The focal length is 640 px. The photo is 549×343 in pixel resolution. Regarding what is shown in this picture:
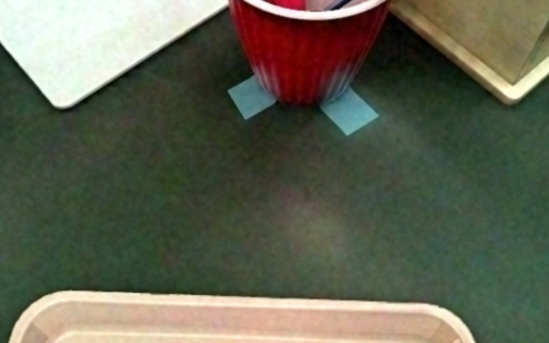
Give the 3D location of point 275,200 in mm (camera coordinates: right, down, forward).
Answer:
(1, 16, 355)

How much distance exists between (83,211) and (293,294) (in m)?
0.123

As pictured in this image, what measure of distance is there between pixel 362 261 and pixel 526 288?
8.5 centimetres

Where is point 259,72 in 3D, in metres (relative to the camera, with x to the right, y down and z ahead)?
(-0.008, -0.056, 0.358)

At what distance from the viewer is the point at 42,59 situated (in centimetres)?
39.5

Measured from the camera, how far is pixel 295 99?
369mm

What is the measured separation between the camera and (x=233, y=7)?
1.022ft

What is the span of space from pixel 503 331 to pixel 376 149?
0.118m

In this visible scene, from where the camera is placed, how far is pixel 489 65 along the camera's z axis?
0.381 m

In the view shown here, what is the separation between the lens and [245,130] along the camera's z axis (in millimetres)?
376

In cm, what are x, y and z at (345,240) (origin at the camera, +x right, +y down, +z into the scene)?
(3.8, 3.6, 34.4)

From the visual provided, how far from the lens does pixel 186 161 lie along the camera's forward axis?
0.367 meters

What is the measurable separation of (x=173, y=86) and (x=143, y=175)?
62mm

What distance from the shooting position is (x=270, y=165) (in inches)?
14.38

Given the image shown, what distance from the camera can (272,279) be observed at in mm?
335

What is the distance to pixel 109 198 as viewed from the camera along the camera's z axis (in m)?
0.357
